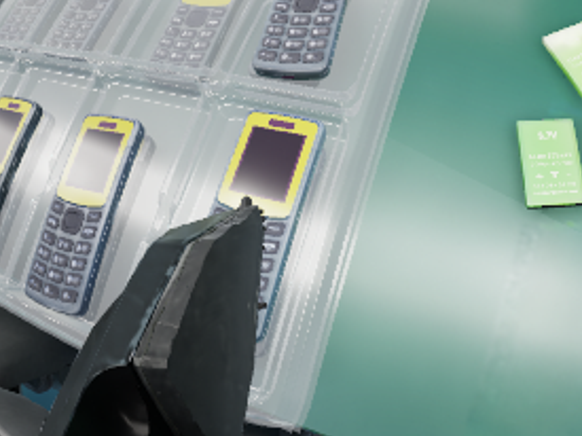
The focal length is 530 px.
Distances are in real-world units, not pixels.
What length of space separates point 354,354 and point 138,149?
174 mm

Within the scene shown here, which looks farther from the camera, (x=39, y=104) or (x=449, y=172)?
(x=39, y=104)

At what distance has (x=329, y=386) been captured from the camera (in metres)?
0.263

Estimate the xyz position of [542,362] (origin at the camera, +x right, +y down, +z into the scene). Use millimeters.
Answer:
(122, 76, 237)

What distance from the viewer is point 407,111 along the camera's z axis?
0.302 metres

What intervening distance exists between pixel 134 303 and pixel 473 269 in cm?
22.5

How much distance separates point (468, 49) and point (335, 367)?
0.207 meters

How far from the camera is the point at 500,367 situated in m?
0.242

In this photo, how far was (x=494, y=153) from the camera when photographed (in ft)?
0.915

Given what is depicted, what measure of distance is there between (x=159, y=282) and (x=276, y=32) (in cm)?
26.3

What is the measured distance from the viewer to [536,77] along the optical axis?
0.941ft

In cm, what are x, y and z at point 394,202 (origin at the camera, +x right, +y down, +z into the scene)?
(5.7, -0.9, 28.6)

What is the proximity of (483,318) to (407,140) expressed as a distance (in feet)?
0.362

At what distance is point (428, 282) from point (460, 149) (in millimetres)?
79

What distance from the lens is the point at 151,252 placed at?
0.079 meters

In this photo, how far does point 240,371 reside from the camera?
8.6 cm

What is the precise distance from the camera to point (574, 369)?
0.231 m

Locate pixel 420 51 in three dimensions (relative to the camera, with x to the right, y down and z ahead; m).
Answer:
(0.079, -0.105, 0.313)

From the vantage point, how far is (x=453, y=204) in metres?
0.276
